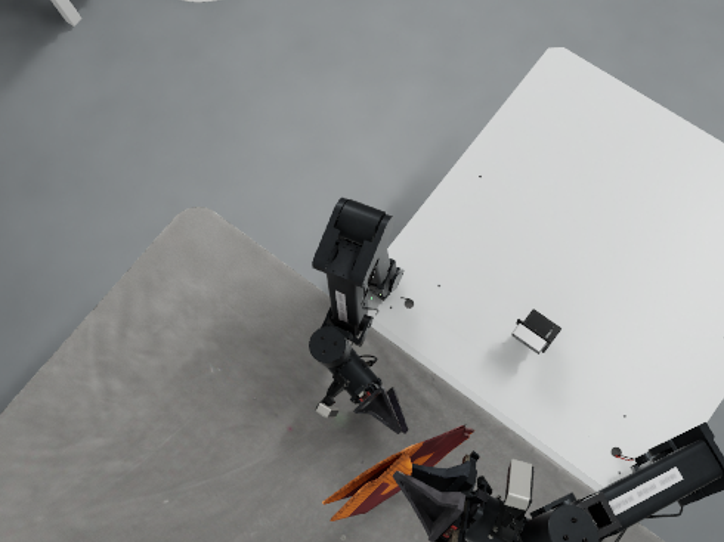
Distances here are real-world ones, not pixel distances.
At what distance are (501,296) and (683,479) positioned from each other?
64.2 cm

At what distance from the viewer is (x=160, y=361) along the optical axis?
65.00 inches

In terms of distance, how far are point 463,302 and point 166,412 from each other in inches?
23.87

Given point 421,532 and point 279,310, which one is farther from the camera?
point 279,310

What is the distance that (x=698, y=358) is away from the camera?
1582mm

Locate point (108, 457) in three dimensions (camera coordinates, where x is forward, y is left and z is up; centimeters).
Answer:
(159.4, 47.7, -35.1)

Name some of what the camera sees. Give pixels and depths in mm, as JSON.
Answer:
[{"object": "dark red garment", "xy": [370, 495], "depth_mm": 1008}]

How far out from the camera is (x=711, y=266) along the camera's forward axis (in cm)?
163.5

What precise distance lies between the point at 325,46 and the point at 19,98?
3.273 ft

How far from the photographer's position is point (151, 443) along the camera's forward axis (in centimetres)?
159.8

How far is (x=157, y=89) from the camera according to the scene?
8.980 ft

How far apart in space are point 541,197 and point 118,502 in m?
1.000

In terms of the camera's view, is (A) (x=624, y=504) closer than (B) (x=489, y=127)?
Yes

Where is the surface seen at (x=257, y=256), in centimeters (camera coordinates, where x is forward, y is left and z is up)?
(171.2, 20.9, 2.9)

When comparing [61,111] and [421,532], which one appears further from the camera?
[61,111]

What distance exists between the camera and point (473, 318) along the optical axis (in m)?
1.636

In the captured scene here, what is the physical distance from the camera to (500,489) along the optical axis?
60.31 inches

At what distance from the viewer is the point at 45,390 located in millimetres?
1644
